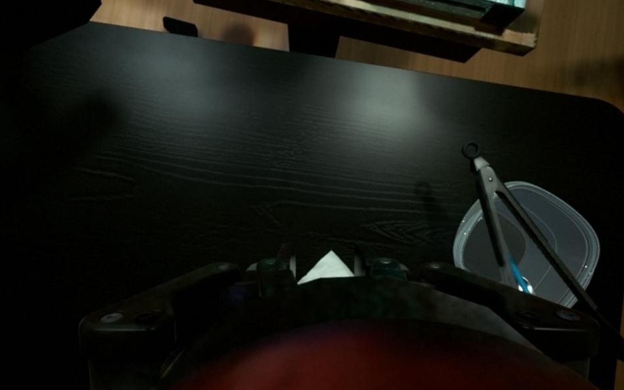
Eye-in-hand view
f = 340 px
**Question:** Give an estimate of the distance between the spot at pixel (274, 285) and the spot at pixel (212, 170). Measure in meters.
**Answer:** 0.419m

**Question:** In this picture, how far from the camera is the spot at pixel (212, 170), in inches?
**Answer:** 19.4in

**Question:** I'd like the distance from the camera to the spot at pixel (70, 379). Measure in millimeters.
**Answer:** 472mm

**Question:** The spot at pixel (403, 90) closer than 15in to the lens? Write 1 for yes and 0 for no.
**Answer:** 0

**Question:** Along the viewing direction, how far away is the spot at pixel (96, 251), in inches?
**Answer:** 18.9in

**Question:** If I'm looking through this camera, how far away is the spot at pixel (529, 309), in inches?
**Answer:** 3.7in

